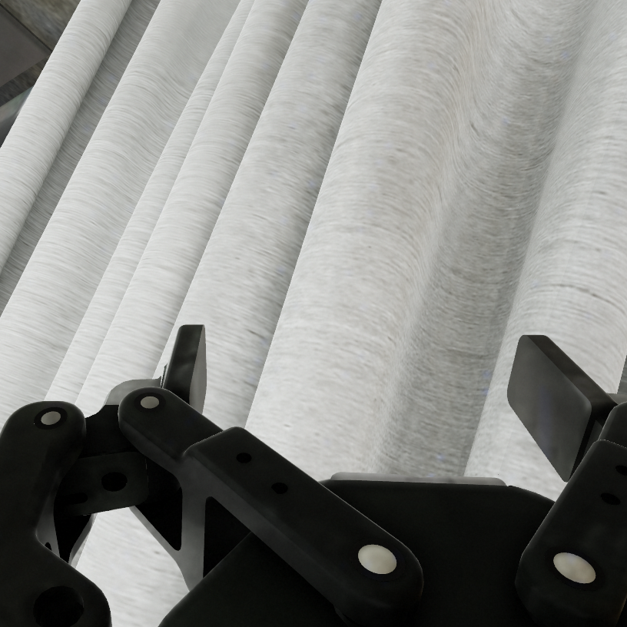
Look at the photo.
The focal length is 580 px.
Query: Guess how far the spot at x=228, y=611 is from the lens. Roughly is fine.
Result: 3 in
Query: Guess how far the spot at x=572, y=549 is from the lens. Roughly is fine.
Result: 3 in
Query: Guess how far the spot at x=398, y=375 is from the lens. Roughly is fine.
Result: 12 in
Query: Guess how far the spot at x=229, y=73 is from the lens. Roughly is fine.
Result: 17 in
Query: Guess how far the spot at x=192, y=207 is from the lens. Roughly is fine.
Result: 16 in
